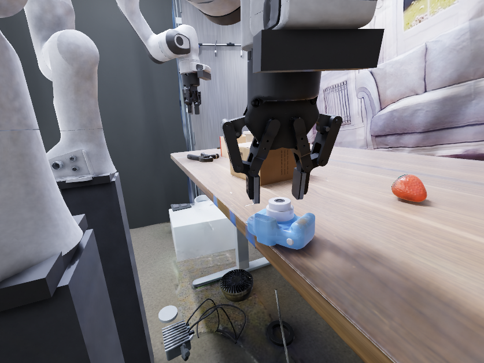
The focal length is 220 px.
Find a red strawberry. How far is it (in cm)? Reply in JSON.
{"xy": [405, 191], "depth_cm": 36.8}
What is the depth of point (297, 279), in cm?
22.7
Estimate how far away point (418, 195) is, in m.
0.357
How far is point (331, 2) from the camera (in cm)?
14.0
